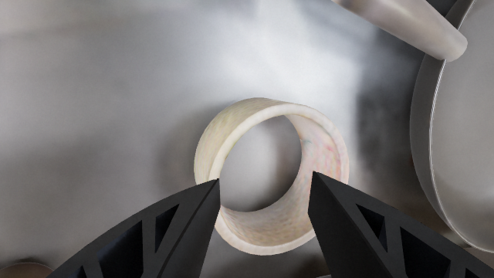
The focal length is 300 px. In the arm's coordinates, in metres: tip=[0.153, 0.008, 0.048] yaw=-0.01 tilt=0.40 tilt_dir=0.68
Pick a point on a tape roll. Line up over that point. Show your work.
Tape roll: at (317, 131)
Where the gripper would land: (198, 125)
Offset right in the image ≈ 0.068 m
Offset up in the image ≈ -0.002 m
Image right, in the arm's axes = (cos(yaw), sin(yaw)) = (cos(-0.01), sin(-0.01)) = (1.000, -0.010)
Image up, in the arm's axes = (-sin(yaw), cos(yaw)) = (0.010, 1.000)
Move = offset right × image right + offset up × image up = 0.068 × (1.000, -0.010) + (-0.002) × (0.010, 1.000) = (0.068, -0.003) m
Goal = tip + move = (0.153, 0.008) + (0.068, -0.003) = (0.221, 0.005) m
Distance to move = √(0.068² + (-0.003)²) = 0.068 m
Lined up already (within 0.02 m)? 0.068 ≥ 0.02, so no
